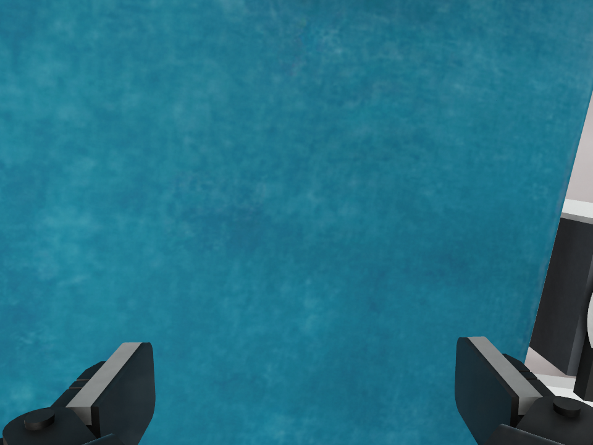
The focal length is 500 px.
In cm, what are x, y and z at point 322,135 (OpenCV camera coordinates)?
(2.2, -7.2, 41.6)

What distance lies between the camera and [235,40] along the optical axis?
0.405 meters

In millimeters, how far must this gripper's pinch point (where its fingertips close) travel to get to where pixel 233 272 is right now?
287

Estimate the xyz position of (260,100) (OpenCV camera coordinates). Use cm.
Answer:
(-2.9, -9.9, 41.2)

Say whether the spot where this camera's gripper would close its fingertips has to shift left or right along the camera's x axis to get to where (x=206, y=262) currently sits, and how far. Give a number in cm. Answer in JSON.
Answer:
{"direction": "left", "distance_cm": 7.9}

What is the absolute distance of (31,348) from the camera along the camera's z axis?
1.424 feet

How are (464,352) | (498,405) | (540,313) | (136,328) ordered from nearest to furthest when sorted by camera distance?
1. (498,405)
2. (464,352)
3. (136,328)
4. (540,313)

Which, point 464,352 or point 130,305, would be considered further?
point 130,305

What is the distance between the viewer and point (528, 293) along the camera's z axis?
17.21 inches

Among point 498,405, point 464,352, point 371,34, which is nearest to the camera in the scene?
point 498,405

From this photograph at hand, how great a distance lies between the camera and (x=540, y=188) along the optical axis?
42.5 cm

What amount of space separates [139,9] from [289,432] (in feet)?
1.233

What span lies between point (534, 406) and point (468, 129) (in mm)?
354

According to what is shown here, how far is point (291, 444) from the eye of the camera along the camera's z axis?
0.450 meters

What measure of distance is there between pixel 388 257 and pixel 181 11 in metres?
0.261

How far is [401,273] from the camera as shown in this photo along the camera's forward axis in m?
0.432

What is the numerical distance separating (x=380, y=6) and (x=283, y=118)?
119 mm

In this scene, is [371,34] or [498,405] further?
[371,34]

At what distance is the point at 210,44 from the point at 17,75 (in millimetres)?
152

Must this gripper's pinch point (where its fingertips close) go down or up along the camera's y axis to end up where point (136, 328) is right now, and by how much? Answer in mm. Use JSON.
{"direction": "down", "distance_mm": 49}

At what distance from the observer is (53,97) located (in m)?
0.409

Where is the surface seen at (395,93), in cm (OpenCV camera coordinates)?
(8.2, -10.7, 41.3)

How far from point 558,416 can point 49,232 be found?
1.360 ft

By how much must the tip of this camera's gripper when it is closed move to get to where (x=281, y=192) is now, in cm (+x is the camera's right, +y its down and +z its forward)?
(-1.5, -6.6, 27.4)

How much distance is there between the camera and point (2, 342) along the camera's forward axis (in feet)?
1.420

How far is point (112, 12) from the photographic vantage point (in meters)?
0.401

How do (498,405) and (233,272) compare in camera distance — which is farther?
(233,272)
